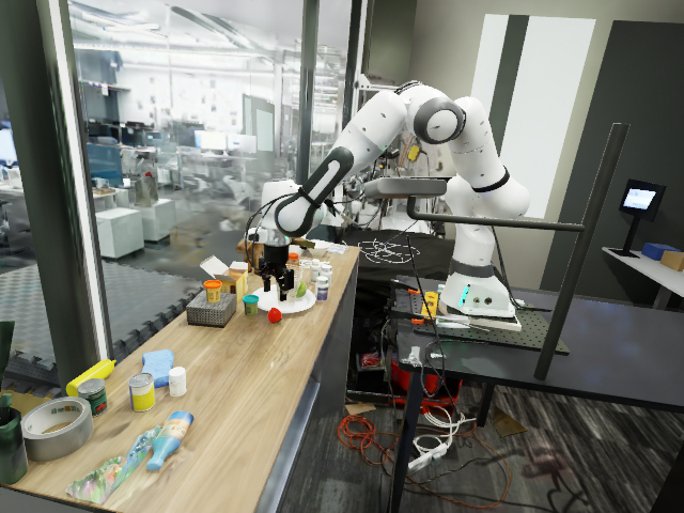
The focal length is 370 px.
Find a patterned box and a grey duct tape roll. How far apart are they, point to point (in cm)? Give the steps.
Patterned box: at (203, 308), depth ~ 107.4 cm
Grey duct tape roll: at (55, 413), depth ~ 70.8 cm
Gap across the image ~ 20.8 cm
Depth gap = 107.4 - 70.8 = 36.6 cm
Straight-line distance = sqrt(gap across the image**2 + depth gap**2) = sqrt(20.8**2 + 36.6**2) = 42.1 cm
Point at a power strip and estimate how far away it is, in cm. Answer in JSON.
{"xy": [437, 451], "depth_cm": 201.6}
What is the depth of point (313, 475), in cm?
187.2
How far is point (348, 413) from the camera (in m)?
2.287
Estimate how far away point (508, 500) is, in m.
1.827
